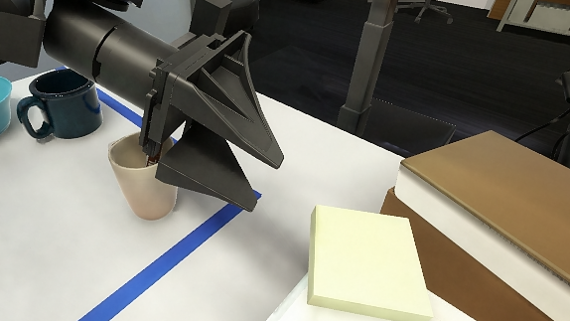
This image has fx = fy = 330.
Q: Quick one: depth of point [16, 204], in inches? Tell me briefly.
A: 16.4 inches or so.
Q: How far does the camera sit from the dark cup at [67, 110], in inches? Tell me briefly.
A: It's roughly 19.4 inches from the lens.
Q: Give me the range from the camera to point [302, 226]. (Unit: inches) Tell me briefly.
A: 18.2 inches.
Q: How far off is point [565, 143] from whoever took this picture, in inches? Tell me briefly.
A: It's roughly 43.8 inches from the lens.
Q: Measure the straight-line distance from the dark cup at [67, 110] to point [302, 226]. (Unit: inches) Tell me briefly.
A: Straight line: 16.4 inches.
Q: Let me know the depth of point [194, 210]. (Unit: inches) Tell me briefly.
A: I'd say 17.9 inches.
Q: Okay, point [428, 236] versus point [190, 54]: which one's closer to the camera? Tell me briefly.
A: Point [190, 54] is in front.
